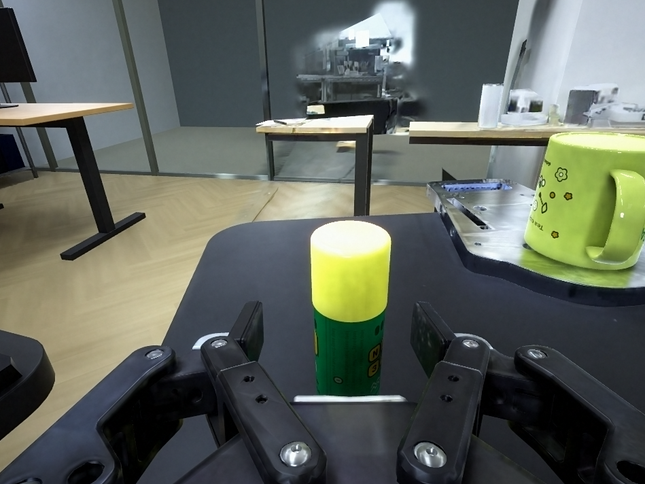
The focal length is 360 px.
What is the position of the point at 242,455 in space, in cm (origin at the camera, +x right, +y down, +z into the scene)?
(-1.7, 4.5, 7.6)

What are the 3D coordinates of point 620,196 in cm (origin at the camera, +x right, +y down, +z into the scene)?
(19.9, -3.1, 24.1)

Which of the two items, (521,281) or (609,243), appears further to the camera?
(521,281)

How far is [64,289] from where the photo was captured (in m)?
1.654

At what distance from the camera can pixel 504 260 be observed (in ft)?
1.018

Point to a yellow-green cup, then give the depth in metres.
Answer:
[571, 223], 0.288 metres

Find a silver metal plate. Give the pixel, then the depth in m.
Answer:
(489,247), 0.331 m

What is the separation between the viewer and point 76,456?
2.87 inches

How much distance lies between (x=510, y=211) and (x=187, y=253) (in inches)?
71.52

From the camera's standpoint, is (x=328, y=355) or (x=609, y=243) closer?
(x=328, y=355)

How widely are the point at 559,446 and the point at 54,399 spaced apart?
140.7 centimetres

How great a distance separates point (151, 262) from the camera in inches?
73.71

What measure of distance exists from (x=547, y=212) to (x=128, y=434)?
0.328 meters

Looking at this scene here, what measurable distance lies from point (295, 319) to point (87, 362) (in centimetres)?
130.3

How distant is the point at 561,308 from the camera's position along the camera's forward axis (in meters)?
0.278

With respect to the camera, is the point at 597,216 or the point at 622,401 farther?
the point at 597,216

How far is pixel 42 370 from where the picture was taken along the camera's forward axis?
21.6 cm

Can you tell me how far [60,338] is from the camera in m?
1.353

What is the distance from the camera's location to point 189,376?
0.110 meters
